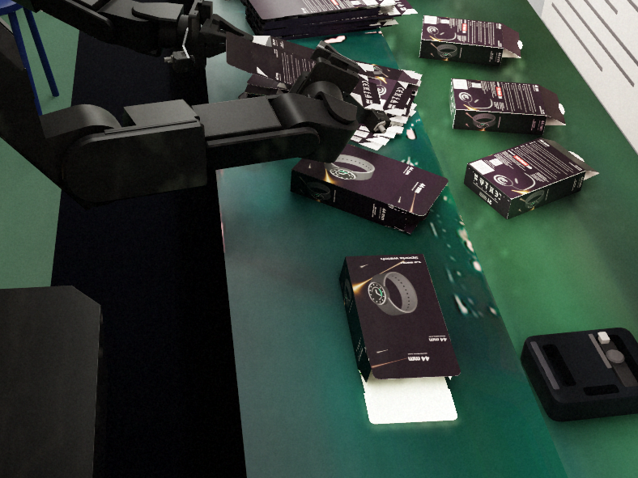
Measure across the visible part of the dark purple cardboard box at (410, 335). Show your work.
Actual size ≈ 11.2 cm
Endpoints: (353, 348), (446, 328)
Size in pixels = √((446 - 353)² + (348 - 328)²) = 95 px
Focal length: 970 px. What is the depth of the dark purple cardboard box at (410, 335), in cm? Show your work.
Depth = focal length × actual size / size in pixels = 970 × 11.2 / 95 = 114.4 cm
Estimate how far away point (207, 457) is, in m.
1.929
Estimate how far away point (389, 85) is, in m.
1.594
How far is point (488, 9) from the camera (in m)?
2.017
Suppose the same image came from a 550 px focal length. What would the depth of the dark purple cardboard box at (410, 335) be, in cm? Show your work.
Depth = focal length × actual size / size in pixels = 550 × 11.2 / 95 = 64.8 cm
